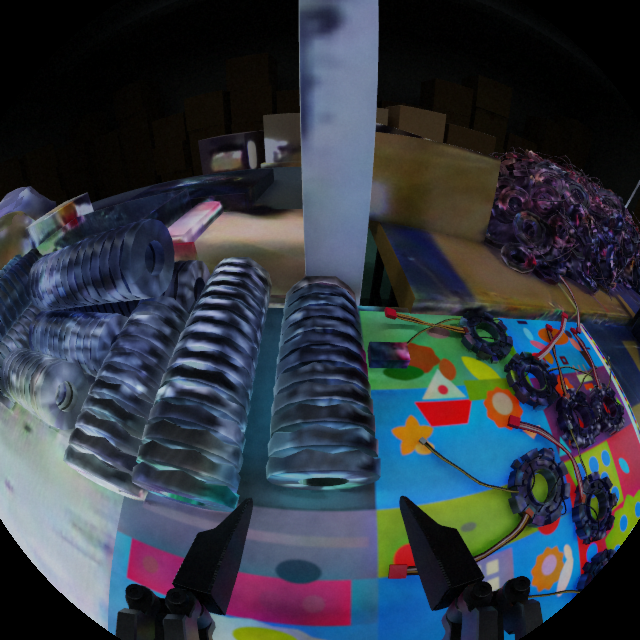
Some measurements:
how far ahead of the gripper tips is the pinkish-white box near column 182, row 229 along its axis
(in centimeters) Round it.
about 28 cm
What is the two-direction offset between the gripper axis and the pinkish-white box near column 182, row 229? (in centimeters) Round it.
left 23 cm, up 22 cm
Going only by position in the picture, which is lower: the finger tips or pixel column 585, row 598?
pixel column 585, row 598
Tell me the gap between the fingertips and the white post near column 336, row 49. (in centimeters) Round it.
about 27 cm
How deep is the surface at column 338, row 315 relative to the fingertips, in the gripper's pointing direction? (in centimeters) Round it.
about 7 cm
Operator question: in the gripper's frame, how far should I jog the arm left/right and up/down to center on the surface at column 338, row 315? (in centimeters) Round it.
right 1 cm, up 8 cm
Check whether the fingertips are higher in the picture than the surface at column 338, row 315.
no
